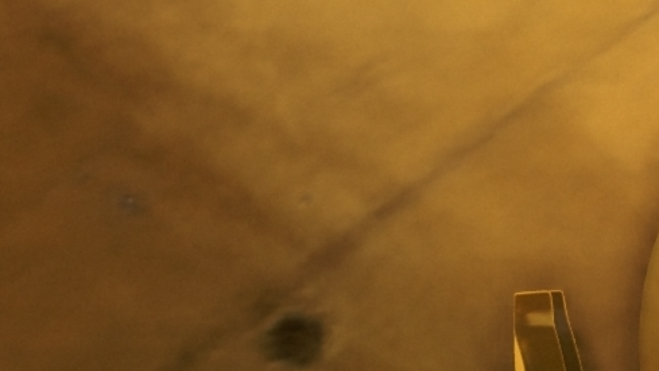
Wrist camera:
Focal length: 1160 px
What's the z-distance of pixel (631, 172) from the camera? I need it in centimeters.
17.7 cm.
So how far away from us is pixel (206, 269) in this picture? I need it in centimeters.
18.2 cm.
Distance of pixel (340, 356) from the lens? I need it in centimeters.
18.0 cm.
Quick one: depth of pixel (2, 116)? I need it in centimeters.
18.6 cm.
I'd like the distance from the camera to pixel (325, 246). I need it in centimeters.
18.1 cm.
